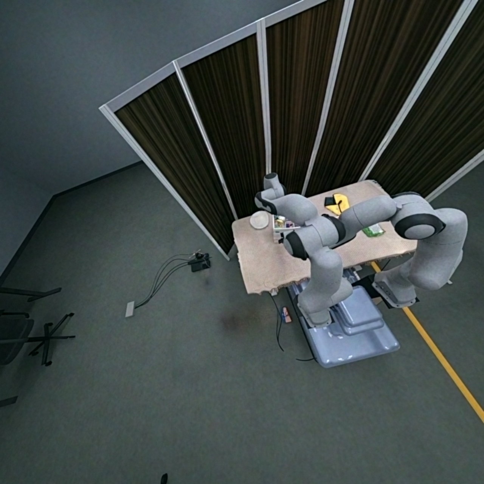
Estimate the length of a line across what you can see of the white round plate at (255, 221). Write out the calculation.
Actual size ≈ 17.8 cm
Opposite edges: (250, 219), (268, 219)
Apparent size = 268 - 250 = 18 px
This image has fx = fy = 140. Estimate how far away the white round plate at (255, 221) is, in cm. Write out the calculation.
Depth = focal length × actual size / apparent size = 140 × 17.8 / 18 = 138.4 cm
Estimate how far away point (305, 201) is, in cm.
54.0
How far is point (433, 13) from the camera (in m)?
0.651
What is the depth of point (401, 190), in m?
1.383
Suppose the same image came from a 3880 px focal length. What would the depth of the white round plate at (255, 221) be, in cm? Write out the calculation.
Depth = focal length × actual size / apparent size = 3880 × 17.8 / 18 = 3836.9 cm
